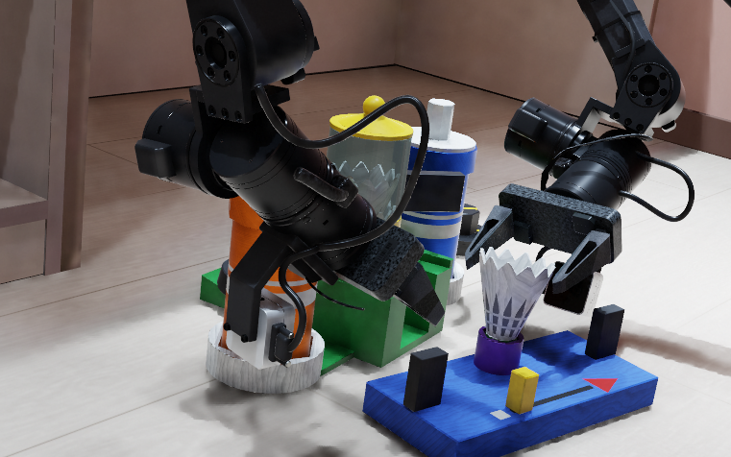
depth from camera for the blue rectangular board at (459, 420)
Answer in a sentence.
In camera coordinates, the blue rectangular board at (459, 420) has a depth of 88.1 cm.
Along the viewing direction, how far away is pixel (42, 378)? Answer in a sentence.
From where the picture was taken, pixel (42, 378) is about 92.5 cm away.
How far does the camera sit from the shuttlecock at (522, 280)? Answer in a sentence.
The shuttlecock at (522, 280) appears at a camera distance of 93.5 cm.
Okay, pixel (108, 174) versus pixel (39, 69): which one's closer to the camera? Answer in a sentence.
Between pixel (39, 69) and pixel (108, 174), the nearer to the camera turns out to be pixel (39, 69).
Where along the depth axis is the white stopper at (438, 130), counting from the camera? Answer in a sentence.
The distance between the lens and the white stopper at (438, 130) is 113.2 cm.
distance camera pixel (242, 302)
Answer in a sentence.
In camera coordinates, pixel (242, 302) has a depth of 76.3 cm.
